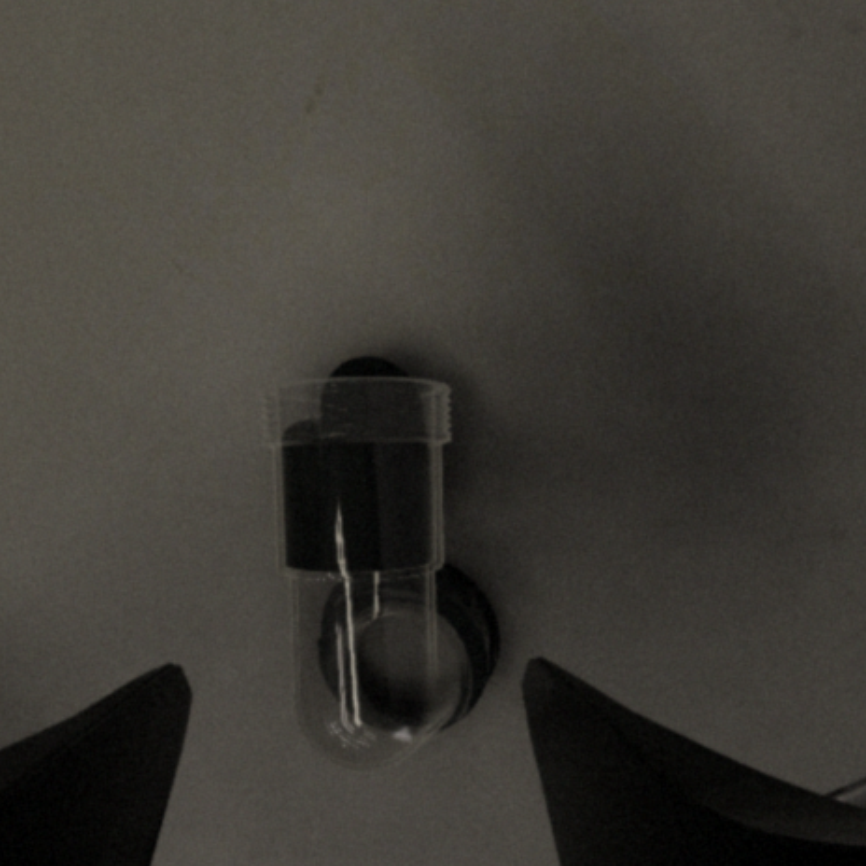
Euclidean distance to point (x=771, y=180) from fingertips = 178 mm.
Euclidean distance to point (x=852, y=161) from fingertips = 192 mm.
